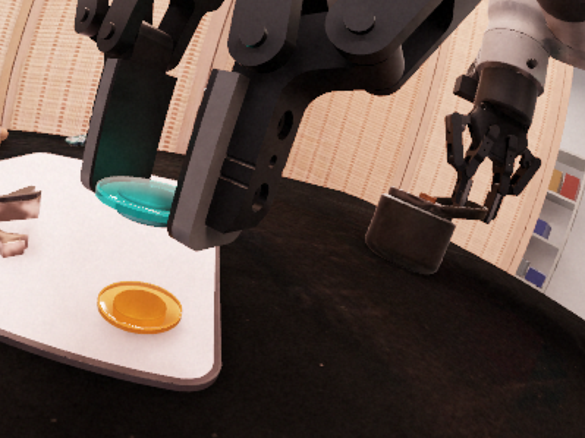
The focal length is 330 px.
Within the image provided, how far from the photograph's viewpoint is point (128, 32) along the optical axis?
6.8cm

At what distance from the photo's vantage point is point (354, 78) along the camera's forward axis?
0.194 feet

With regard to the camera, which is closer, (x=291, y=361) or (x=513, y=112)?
(x=291, y=361)

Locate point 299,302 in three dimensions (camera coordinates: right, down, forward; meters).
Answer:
(0.004, 0.044, 0.171)

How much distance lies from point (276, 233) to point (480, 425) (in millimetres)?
218

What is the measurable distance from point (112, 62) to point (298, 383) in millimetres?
116

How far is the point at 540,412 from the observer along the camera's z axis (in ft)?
0.414

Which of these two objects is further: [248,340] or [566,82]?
[566,82]

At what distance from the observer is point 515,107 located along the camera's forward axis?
0.291 metres

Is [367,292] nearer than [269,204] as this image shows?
No

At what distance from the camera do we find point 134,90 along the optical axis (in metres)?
0.076

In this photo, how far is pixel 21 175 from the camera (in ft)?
0.684

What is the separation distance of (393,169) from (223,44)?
765mm

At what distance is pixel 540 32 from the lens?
26.5 centimetres

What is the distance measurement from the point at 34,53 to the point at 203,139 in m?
0.914

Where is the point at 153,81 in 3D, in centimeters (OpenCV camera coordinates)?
(-3.7, -3.9, 8.1)

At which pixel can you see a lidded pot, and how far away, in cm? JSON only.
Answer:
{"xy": [398, 236], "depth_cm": 31.7}

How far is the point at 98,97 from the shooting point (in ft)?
0.236
